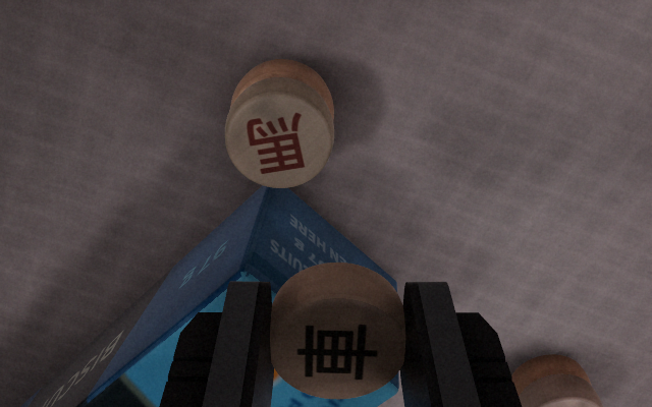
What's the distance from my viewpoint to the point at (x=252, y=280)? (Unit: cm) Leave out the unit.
14.0

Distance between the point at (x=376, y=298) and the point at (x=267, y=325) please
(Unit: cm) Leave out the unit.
1.9

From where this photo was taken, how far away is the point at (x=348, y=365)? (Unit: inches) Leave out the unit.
4.6

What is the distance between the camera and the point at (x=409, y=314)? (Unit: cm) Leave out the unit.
11.1

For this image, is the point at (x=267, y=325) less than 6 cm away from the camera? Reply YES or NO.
NO

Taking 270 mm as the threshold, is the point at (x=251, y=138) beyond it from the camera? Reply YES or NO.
NO

